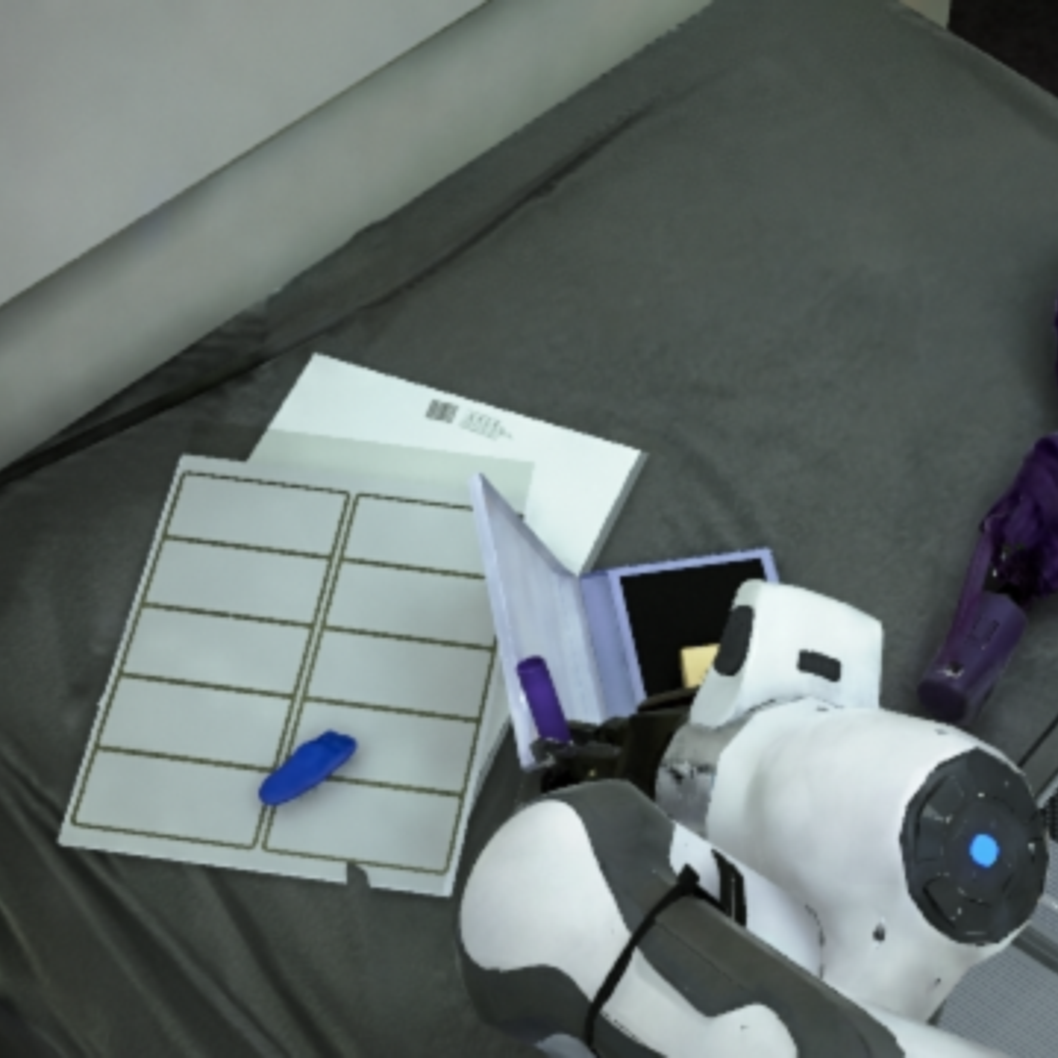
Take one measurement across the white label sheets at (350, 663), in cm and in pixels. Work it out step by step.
Real span: about 21.7 cm
Edge pixels: (129, 619), (493, 693)
Span in the image = sqrt((493 - 129)^2 + (693 - 619)^2) = 371 px
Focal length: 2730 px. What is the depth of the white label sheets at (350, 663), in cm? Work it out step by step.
Distance from the camera = focal length * real span / span in the image = 2730 * 21.7 / 371 = 159.7 cm
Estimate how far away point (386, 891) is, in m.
1.480
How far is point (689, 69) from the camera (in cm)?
189.9
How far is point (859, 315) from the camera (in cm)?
176.1
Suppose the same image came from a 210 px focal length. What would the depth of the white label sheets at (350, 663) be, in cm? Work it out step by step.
Distance from the camera = focal length * real span / span in the image = 210 * 21.7 / 371 = 12.3 cm
